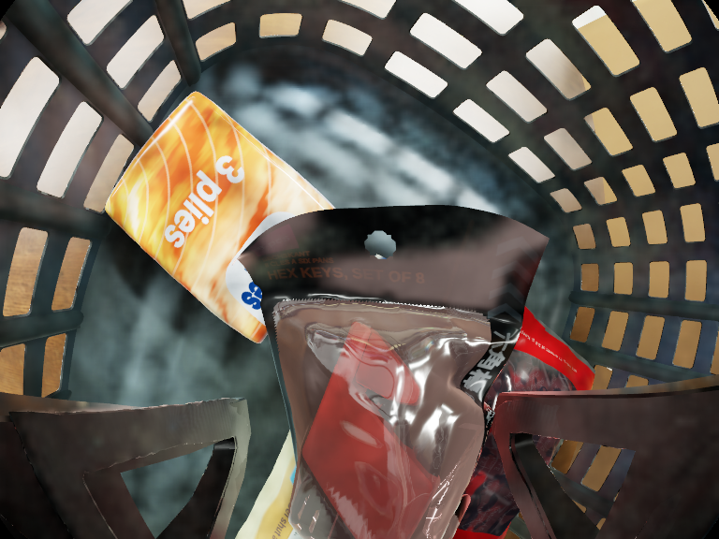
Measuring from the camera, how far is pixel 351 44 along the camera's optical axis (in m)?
0.150

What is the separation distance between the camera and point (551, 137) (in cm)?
20.5

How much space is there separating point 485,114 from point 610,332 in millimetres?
245

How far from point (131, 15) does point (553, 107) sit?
0.461 ft

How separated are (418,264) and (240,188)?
5.5 centimetres

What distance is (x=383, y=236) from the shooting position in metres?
0.128

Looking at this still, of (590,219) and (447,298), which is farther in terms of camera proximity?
(590,219)

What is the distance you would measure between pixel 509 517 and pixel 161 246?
6.02 inches

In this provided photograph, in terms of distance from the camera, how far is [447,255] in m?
0.068

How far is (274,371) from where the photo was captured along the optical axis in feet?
0.380

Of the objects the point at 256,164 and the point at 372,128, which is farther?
the point at 372,128

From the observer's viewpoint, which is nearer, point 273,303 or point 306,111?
point 273,303

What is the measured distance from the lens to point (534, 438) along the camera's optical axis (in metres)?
0.084

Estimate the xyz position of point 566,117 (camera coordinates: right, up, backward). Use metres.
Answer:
(0.081, 0.059, -0.087)

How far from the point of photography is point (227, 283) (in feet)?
0.279

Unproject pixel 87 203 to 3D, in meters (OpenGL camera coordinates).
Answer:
(-0.142, 0.034, -0.109)

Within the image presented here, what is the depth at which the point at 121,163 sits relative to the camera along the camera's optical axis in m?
0.115
